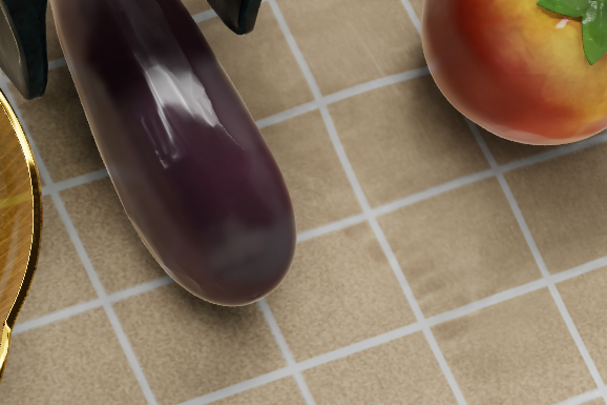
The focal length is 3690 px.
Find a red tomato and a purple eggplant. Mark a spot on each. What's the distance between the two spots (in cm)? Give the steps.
Red tomato: pixel (514, 45), depth: about 113.2 cm
Purple eggplant: pixel (221, 167), depth: about 109.5 cm
Offset across the image: about 9.8 cm
Depth offset = 113.2 - 109.5 = 3.7 cm
Total distance = sqrt(offset across the image^2 + depth offset^2) = sqrt(9.8^2 + 3.7^2) = 10.5 cm
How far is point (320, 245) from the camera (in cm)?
114.6
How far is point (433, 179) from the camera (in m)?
1.165
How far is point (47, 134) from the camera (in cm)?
113.5
